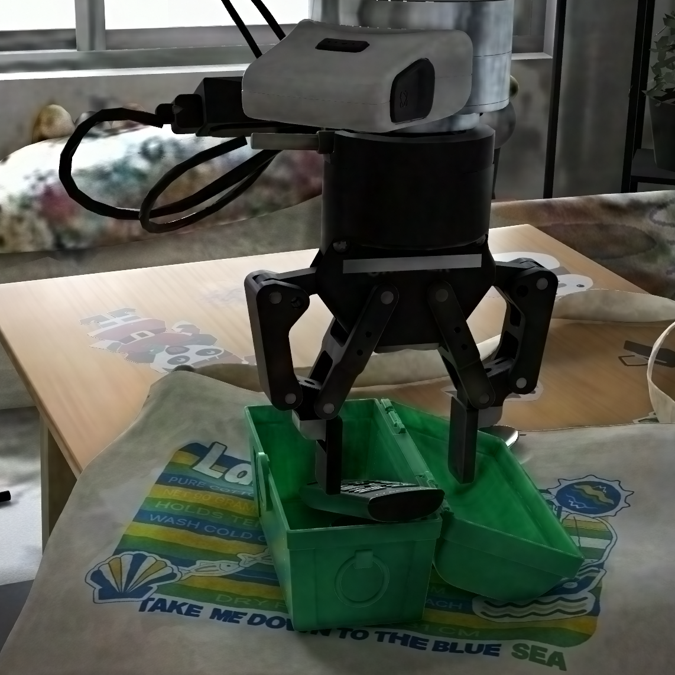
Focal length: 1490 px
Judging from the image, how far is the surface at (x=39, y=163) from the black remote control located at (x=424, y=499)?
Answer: about 1.842 m
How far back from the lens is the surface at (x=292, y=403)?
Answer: about 0.661 m
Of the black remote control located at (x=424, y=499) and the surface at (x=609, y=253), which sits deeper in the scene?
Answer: the surface at (x=609, y=253)
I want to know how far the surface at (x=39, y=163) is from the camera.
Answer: about 2.422 m
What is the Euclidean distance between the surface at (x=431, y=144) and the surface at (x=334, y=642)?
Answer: about 0.253 m
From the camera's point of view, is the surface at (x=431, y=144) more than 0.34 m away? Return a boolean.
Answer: true
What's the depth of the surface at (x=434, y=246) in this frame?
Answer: about 0.632 m
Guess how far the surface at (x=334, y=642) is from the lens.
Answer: about 0.719 m
